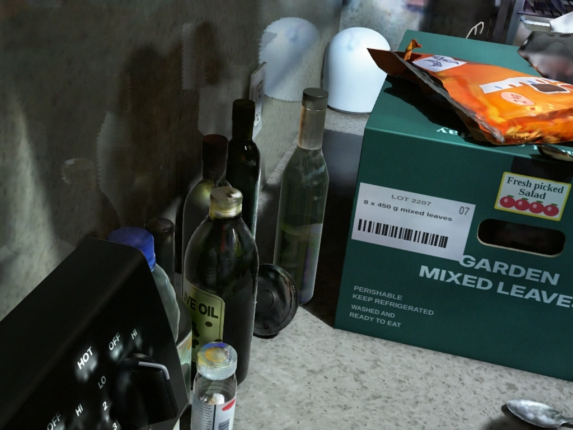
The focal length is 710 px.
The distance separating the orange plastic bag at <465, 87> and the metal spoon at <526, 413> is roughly 39.8 centimetres.
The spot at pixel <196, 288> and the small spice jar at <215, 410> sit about 12.9 centimetres from each other.
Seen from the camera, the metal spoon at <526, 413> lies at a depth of 85.9 centimetres.
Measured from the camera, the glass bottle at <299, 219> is 93.6 centimetres away.
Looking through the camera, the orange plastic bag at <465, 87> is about 84.1 centimetres away.
